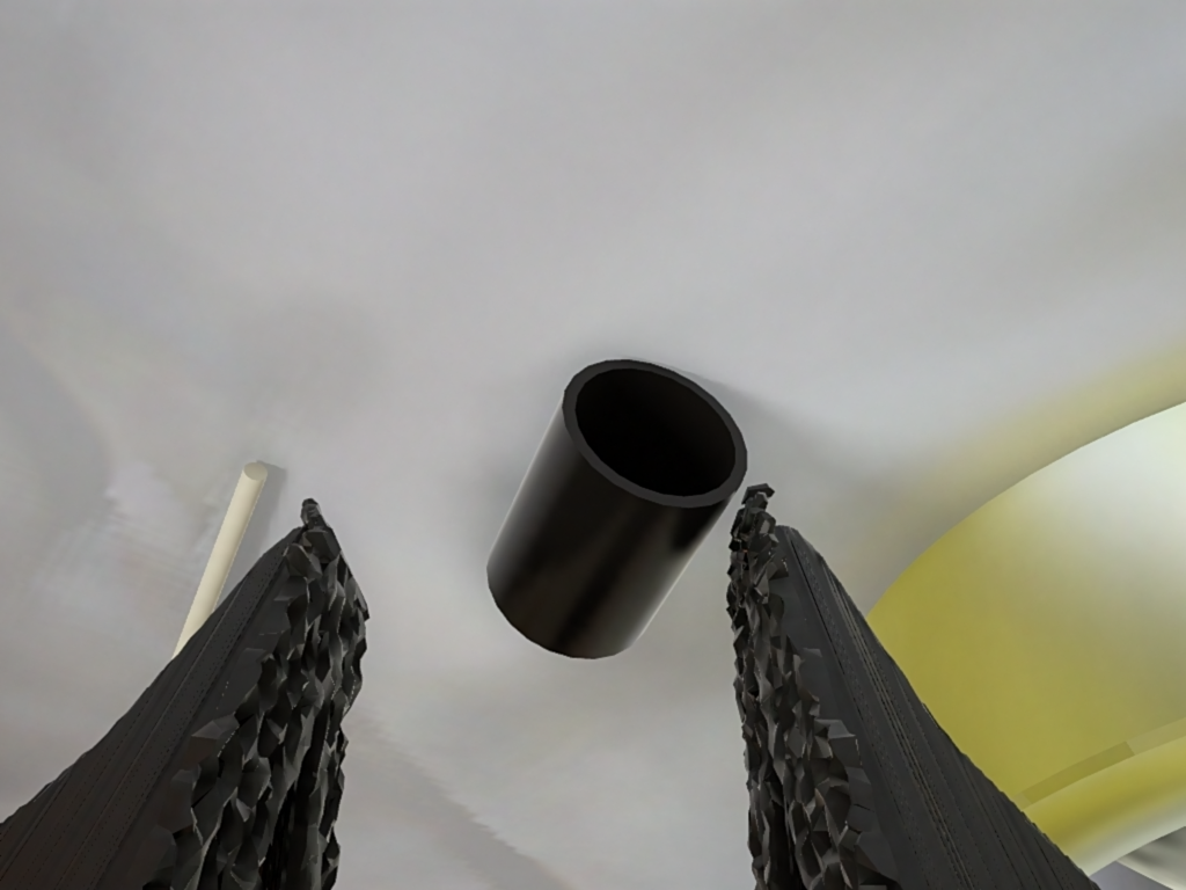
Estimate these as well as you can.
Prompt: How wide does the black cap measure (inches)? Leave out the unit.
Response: 0.7

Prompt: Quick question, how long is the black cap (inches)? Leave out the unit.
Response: 1.2

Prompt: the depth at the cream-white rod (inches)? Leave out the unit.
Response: 4.7

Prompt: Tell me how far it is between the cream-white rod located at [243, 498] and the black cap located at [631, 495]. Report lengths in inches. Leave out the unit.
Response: 1.8

